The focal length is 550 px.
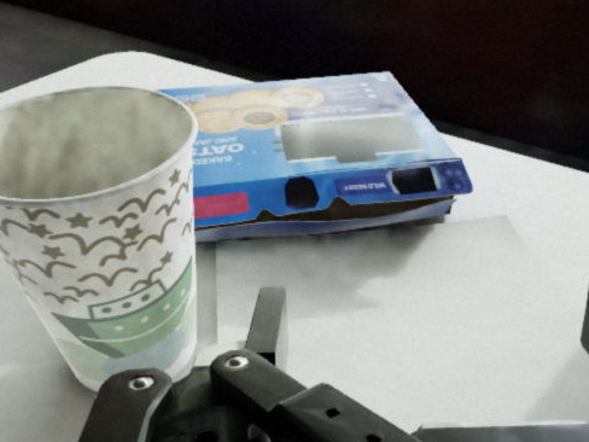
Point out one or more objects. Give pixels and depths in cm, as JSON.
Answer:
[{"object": "blue snack box", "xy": [330, 126], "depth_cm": 36.9}, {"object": "paper coffee cup", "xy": [79, 244], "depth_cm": 18.6}]

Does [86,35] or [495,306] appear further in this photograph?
[86,35]

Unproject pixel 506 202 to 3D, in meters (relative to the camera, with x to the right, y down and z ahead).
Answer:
(0.142, -0.012, 0.369)

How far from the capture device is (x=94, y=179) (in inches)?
10.21

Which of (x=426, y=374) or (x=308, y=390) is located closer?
(x=308, y=390)

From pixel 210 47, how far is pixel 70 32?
0.420m

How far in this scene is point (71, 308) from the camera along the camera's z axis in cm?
20.7

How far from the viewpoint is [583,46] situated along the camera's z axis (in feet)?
2.810

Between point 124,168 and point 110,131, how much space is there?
1.8 cm

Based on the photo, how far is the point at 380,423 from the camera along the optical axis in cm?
8.7

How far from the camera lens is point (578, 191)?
1.241 feet

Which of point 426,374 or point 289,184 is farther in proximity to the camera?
point 289,184

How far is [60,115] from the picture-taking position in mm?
242

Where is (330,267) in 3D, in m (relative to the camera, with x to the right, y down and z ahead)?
(0.020, 0.027, 0.314)

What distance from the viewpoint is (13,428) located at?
237 mm

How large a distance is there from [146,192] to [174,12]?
123.0 centimetres

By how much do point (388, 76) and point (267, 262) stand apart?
0.203 meters

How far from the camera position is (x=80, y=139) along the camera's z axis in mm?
249
